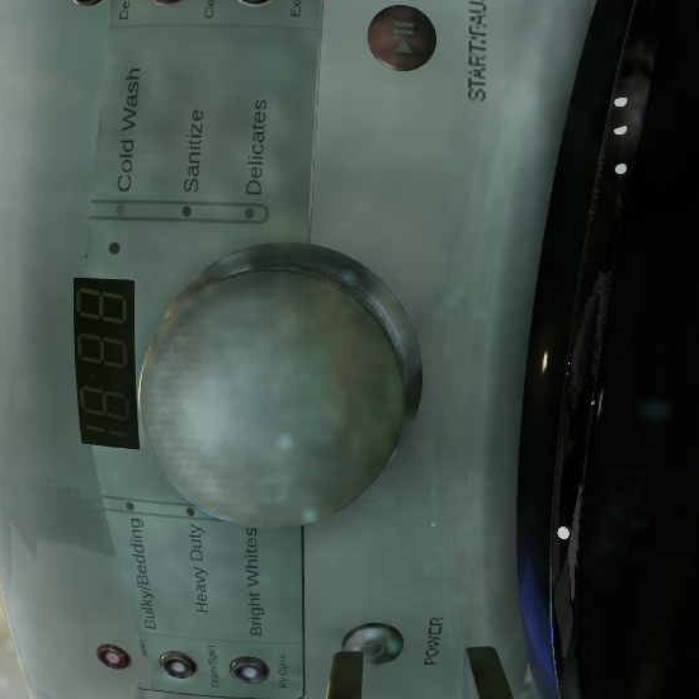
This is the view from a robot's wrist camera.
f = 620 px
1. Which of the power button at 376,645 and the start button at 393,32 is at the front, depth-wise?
the start button
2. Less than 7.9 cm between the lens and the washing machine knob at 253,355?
no
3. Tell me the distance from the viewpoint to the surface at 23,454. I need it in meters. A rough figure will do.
0.14 m
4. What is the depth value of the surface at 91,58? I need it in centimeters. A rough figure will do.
12 cm
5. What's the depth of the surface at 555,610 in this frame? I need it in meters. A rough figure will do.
0.15 m
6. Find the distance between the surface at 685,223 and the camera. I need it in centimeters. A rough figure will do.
12 cm
